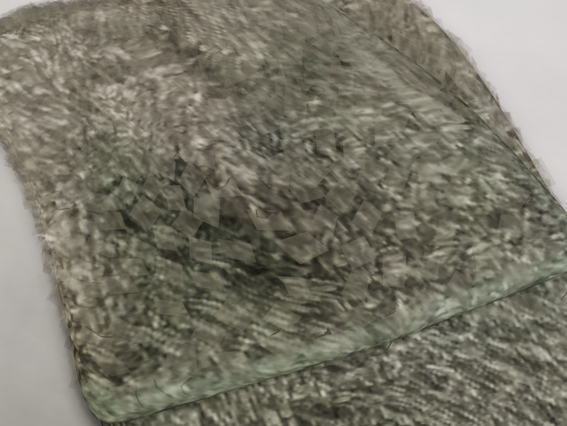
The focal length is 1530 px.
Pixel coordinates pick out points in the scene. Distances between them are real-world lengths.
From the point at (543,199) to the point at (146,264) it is 10.5 cm.
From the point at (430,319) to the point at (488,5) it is 11.5 cm.
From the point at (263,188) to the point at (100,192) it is 4.0 cm.
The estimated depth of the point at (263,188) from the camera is 38.0 cm.
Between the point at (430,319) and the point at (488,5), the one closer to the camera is the point at (430,319).
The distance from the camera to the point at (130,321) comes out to 35.4 cm.
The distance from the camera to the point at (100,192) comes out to 37.4 cm.
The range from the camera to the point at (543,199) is 39.3 cm.
